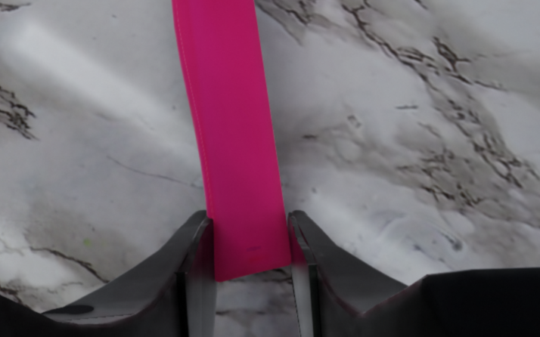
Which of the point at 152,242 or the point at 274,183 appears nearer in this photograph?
the point at 274,183

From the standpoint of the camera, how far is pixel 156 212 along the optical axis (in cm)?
19.1

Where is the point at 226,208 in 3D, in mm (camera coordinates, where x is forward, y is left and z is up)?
(137, 13, -12)

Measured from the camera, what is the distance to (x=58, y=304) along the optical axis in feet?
0.616

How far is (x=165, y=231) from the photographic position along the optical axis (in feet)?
0.623

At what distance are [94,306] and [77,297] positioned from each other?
127mm

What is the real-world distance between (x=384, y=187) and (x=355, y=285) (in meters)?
0.114

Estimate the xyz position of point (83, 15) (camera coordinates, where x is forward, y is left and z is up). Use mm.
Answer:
(198, 80, 66)

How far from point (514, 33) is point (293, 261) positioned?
142 mm

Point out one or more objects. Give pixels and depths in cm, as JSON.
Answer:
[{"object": "pink bar", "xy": [198, 20], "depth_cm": 14.4}]

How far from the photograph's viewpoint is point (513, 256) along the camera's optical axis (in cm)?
18.8

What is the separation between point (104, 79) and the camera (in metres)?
0.196

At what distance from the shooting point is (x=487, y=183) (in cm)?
19.1

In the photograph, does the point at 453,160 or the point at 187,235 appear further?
the point at 453,160

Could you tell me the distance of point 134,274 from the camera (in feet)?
0.306

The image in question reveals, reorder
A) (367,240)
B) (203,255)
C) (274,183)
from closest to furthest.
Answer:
(203,255), (274,183), (367,240)

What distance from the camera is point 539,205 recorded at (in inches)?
7.47

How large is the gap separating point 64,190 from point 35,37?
0.067 m
